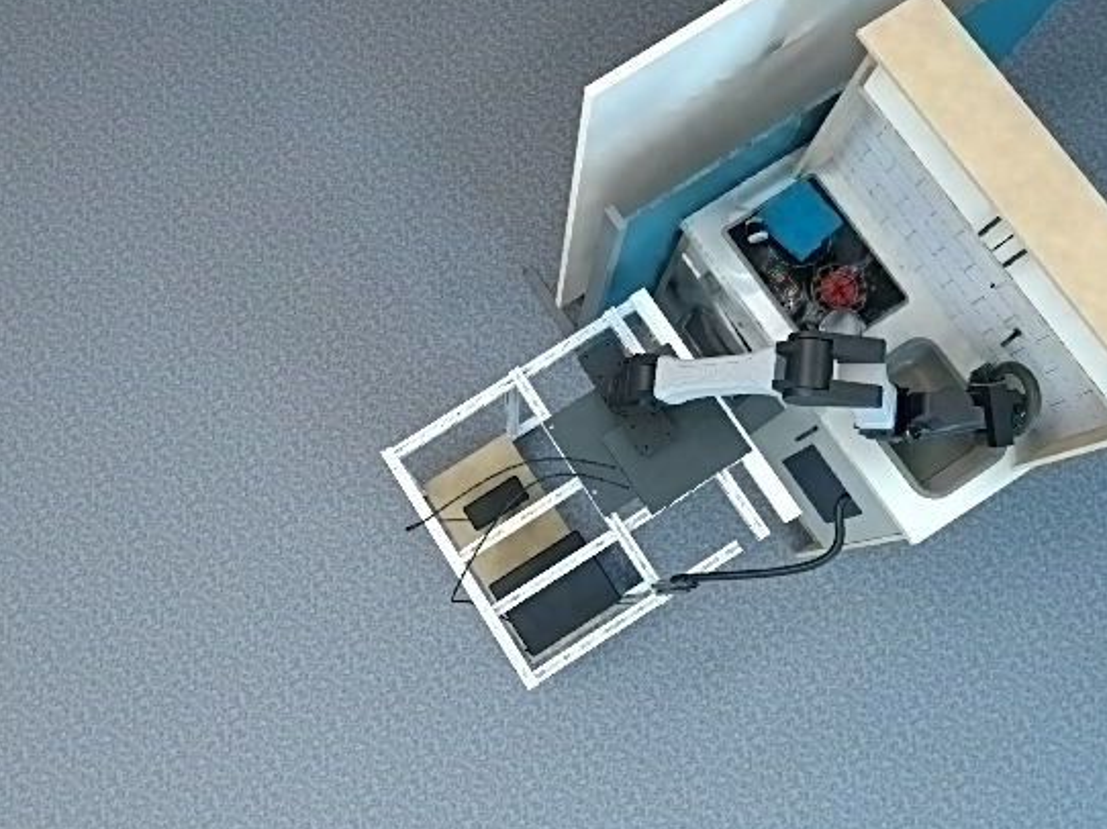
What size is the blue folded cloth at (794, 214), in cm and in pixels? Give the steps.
Physical size ≈ 11.0 cm
Edge pixels: (778, 195), (820, 244)
Size in pixels = √((820 - 778)² + (244 - 195)²) = 65 px
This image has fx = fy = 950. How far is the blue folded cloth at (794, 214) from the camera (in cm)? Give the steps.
Distance = focal length · physical size / size in pixels = 950 · 11.0 / 65 = 160.8 cm
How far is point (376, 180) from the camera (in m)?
2.349
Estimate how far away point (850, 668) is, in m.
2.106
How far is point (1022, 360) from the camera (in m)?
1.474
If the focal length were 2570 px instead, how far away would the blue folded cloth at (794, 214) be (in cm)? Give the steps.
Distance = focal length · physical size / size in pixels = 2570 · 11.0 / 65 = 434.9 cm
